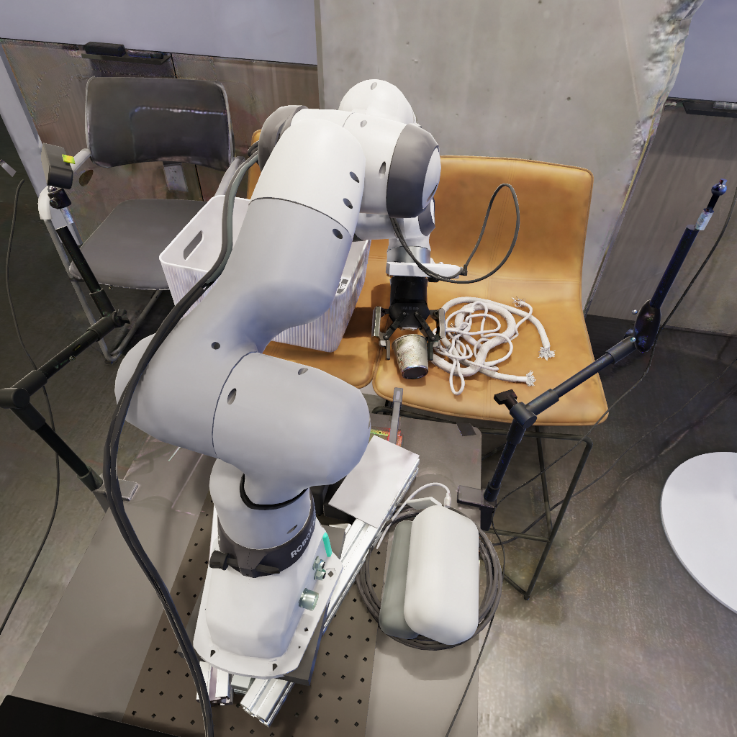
Q1. The grey cup near <411, 354> or the surface at <182, 408>: which one is nearer the camera?
Options: the grey cup near <411, 354> | the surface at <182, 408>
A1. the surface at <182, 408>

Q2. Between the tangled white cord near <453, 358> and the surface at <44, 191>, what's closest to the camera?
Options: the surface at <44, 191> | the tangled white cord near <453, 358>
A2. the tangled white cord near <453, 358>

Q3. Is the white rounded box near <445, 564> nearer the camera than the grey armchair near <169, 116> is?
Options: No | Yes
A3. Yes

Q4. How far off is the surface at <558, 224> from whoever took this picture?
Options: 31.3in | 80.0in | 127.9in | 50.0in
A4. 50.0in

Q5. Distance from the grey cup near <411, 354> to the white rounded box near <445, 564>?
Options: 17.9in | 12.5in
A5. 17.9in

Q6. From the camera's point of view, is the surface at <335, 205> or the surface at <146, 264> farther away?
Options: the surface at <335, 205> | the surface at <146, 264>
A6. the surface at <146, 264>

